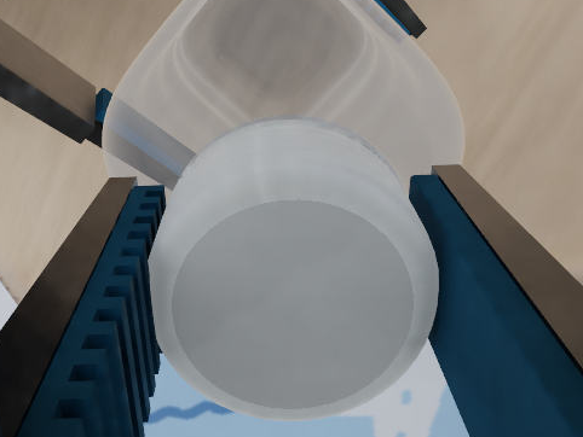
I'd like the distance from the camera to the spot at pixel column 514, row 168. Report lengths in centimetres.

The spot at pixel column 514, row 168 appears at a camera distance of 30.7 cm.

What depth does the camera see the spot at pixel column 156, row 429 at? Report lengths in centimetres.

In camera coordinates, the spot at pixel column 156, row 429 has a depth of 35.1 cm.

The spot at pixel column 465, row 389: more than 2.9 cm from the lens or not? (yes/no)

yes

